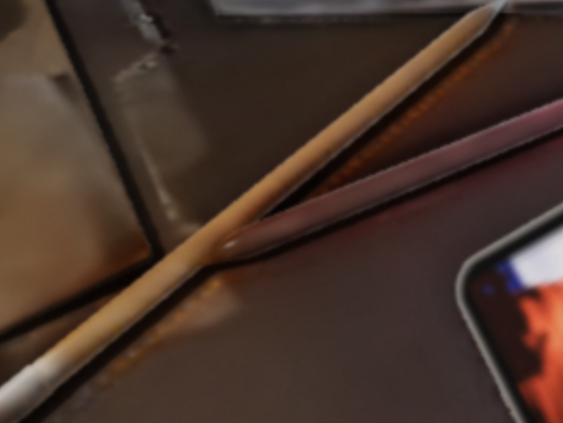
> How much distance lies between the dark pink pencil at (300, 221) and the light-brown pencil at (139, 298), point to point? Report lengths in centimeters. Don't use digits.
Four centimetres
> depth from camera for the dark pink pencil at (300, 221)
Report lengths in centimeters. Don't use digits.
Twenty-two centimetres
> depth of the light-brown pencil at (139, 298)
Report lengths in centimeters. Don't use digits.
Twenty-one centimetres
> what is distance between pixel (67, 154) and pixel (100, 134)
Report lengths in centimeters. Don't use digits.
One centimetre
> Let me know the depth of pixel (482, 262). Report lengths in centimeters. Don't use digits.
Twenty-one centimetres
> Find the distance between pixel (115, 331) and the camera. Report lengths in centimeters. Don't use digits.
Twenty-one centimetres
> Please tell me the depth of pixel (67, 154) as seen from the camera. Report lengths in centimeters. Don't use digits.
Twenty-four centimetres
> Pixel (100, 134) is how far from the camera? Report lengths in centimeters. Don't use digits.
Twenty-four centimetres
